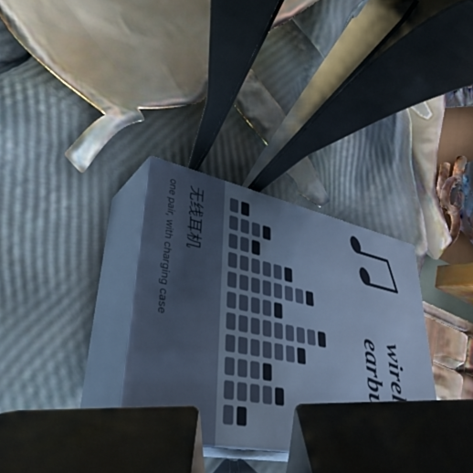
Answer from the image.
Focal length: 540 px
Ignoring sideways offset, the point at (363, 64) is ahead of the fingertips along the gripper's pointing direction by two centimetres.
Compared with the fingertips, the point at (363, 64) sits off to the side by three centimetres right.
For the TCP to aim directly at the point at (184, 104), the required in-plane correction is one centimetre left and eight centimetres up.
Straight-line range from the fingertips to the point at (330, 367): four centimetres.
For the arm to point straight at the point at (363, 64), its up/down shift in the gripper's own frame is eleven centimetres up.
